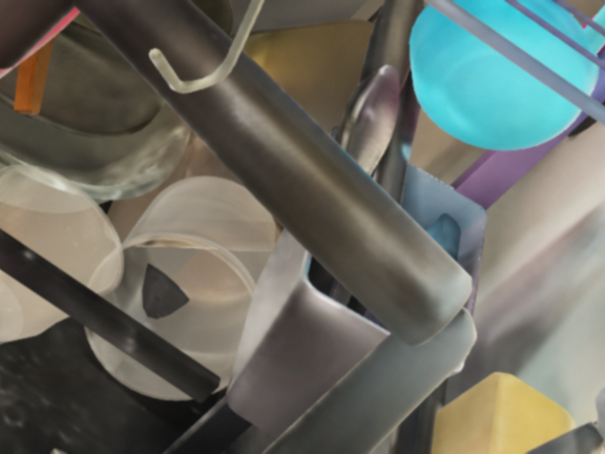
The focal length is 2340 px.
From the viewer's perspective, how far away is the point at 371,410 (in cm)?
81.1

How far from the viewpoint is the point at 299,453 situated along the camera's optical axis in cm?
82.9

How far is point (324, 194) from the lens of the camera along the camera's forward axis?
77.5cm

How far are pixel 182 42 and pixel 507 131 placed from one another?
0.210 meters

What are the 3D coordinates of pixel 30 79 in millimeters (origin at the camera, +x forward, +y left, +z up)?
(1101, 128, 69)

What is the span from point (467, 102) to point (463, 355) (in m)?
0.163

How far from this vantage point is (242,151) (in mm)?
774

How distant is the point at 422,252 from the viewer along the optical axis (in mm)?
784

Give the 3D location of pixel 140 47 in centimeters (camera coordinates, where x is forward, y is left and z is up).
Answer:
(76.9, 5.3, 5.9)

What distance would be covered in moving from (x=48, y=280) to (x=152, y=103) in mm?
199

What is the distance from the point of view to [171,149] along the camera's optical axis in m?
1.240

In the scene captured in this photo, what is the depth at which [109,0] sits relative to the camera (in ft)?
2.512

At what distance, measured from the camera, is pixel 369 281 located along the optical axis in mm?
782

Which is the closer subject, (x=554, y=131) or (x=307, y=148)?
(x=307, y=148)

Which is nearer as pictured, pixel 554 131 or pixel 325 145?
pixel 325 145

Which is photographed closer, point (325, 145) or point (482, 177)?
point (325, 145)

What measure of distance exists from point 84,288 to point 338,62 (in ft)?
1.080
